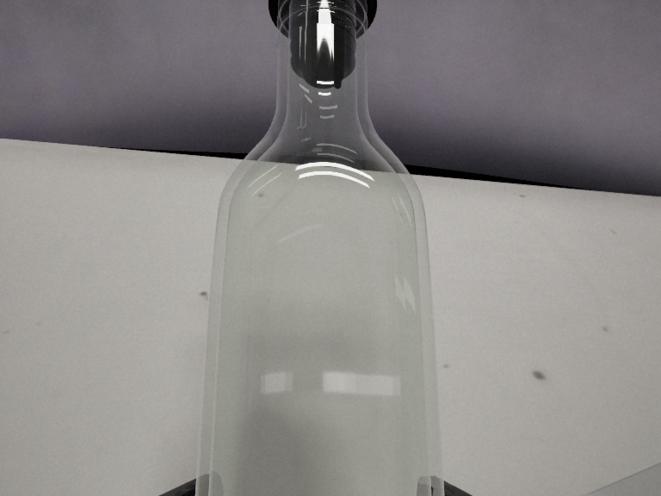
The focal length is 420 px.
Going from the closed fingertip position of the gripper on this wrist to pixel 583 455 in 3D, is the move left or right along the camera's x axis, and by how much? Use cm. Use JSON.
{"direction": "right", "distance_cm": 13.2}

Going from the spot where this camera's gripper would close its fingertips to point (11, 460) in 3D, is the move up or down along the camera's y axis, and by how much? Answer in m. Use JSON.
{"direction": "down", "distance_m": 0.031}

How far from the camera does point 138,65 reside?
14.36 inches

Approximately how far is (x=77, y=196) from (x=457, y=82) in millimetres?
340

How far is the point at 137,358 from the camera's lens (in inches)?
8.91

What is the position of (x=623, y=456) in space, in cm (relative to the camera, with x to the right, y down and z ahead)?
(15.1, 10.8, 21.7)

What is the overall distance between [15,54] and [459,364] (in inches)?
16.64

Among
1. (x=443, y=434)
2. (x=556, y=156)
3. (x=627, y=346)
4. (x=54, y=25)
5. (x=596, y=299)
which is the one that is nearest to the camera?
(x=443, y=434)

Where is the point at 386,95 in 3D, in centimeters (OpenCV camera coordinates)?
(5.3, -14.6, 40.2)

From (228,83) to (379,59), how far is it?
0.139 metres

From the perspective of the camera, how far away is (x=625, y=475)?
0.689ft

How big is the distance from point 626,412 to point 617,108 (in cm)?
30.2

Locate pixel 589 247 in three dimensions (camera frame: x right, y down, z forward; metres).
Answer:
(0.218, 0.000, 0.353)

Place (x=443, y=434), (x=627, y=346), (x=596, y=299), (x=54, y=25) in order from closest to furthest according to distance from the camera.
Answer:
1. (x=443, y=434)
2. (x=627, y=346)
3. (x=596, y=299)
4. (x=54, y=25)

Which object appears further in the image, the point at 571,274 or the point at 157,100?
the point at 157,100

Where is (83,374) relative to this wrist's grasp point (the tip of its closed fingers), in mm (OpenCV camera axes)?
(-124, 4, 97)

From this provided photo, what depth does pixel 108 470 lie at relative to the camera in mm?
184

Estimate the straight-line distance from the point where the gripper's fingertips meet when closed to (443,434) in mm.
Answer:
118

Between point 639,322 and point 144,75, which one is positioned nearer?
point 639,322

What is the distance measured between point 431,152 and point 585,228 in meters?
0.164

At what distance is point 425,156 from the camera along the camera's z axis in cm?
45.4

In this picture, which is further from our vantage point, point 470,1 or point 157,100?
point 157,100

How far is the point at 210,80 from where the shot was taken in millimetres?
380

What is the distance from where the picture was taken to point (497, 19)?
353 mm

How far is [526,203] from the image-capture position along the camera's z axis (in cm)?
39.4

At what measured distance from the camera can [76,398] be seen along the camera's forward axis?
206 millimetres

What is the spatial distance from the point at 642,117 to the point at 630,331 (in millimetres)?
242
